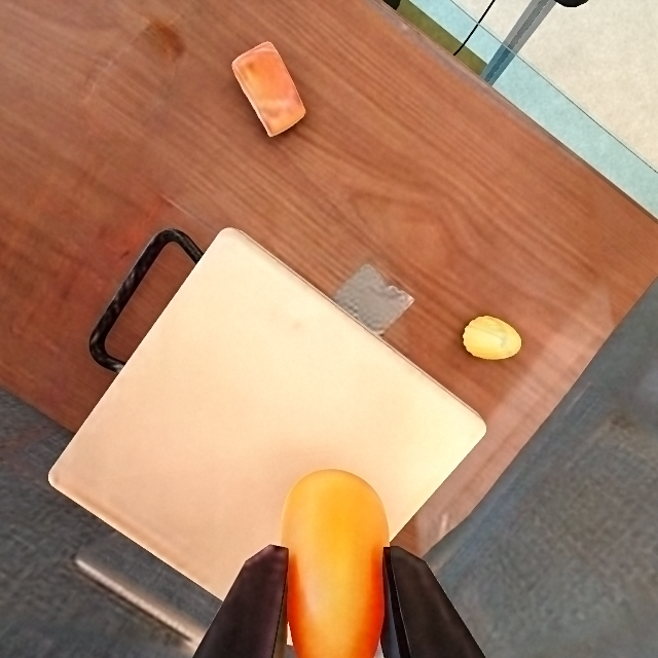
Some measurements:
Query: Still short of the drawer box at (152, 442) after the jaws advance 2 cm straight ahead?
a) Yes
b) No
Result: a
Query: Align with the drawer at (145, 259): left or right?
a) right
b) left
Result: b
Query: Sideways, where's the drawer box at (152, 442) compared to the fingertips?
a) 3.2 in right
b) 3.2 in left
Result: b
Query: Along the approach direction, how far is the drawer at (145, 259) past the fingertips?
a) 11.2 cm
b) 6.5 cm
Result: a
